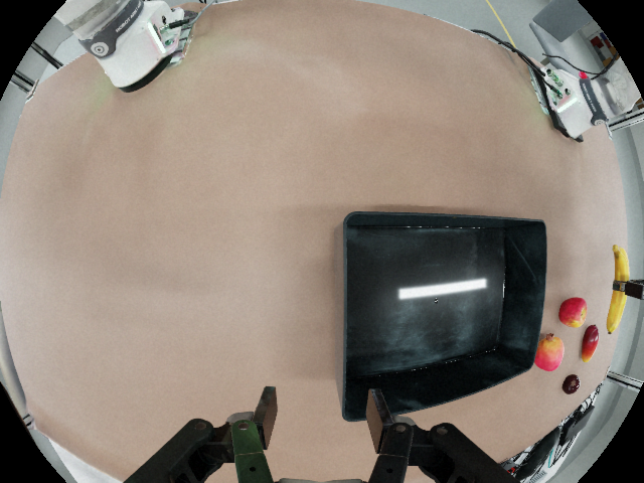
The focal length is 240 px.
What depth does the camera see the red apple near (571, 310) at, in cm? 32.2 cm
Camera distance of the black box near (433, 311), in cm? 33.2 cm
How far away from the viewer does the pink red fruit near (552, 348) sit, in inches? 11.9 in
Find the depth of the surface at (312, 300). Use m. 0.323 m
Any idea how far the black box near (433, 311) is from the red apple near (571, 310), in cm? 39.8 cm
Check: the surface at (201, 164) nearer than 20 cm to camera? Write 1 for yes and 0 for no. 0
